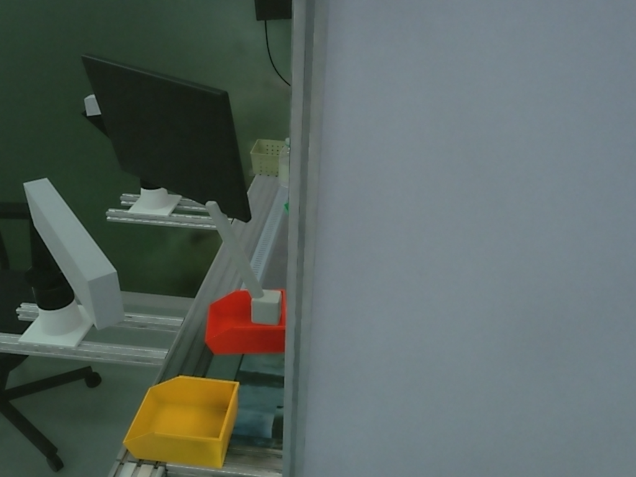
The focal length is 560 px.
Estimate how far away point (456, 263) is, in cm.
65.0
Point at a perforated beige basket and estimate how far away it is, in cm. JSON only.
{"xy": [266, 168], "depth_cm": 206.6}
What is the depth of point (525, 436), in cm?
78.0
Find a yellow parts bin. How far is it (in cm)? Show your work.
Position in the image: (202, 435)
Edge pixels: (136, 414), (233, 425)
Size in the image = √((233 - 136)² + (425 - 414)²) = 98 px
Actual size ≈ 17.6 cm
Distance from the camera = focal length × actual size / size in the image = 560 × 17.6 / 98 = 100.6 cm
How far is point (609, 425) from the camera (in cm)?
75.4
